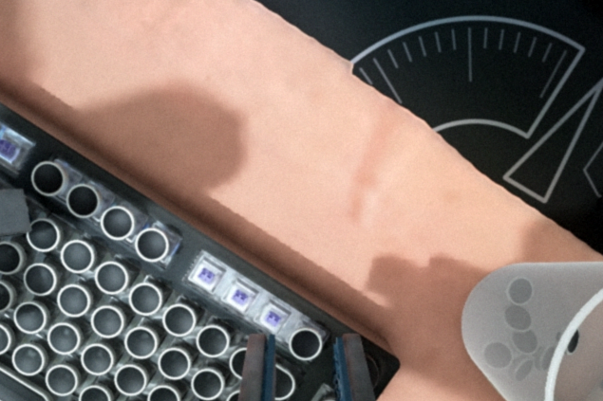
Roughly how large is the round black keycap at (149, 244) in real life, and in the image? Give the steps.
Real size ~ 1.7 cm
Edges: (134, 244), (170, 244)
Size in the image = 170 - 134 = 36 px
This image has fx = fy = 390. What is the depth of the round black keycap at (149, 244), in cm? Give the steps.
Distance = focal length * real size / size in the image = 390 * 1.7 / 36 = 18.4 cm
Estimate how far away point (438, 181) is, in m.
0.221
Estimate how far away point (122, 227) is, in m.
0.188
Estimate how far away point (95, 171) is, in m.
0.193
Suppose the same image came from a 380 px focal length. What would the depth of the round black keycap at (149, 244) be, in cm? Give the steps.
Distance = focal length * real size / size in the image = 380 * 1.7 / 36 = 17.9 cm
